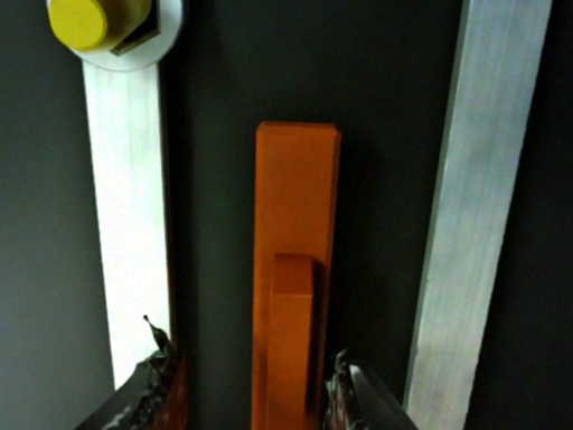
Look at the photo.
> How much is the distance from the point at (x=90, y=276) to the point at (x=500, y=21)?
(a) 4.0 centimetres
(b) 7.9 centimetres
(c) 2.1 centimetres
b
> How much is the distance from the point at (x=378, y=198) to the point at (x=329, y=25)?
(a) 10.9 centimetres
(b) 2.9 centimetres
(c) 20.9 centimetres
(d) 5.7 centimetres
b
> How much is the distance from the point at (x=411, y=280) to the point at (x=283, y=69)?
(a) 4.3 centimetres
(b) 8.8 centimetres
a
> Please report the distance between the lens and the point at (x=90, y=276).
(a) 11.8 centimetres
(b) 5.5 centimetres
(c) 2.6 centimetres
a
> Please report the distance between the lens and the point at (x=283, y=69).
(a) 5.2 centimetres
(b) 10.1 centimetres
b
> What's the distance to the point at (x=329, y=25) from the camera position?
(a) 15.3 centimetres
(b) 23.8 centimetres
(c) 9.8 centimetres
c
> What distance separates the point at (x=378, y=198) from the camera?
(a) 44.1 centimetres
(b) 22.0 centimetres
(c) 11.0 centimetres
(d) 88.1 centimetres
c
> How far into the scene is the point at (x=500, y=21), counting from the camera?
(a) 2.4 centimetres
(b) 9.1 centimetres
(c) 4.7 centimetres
b
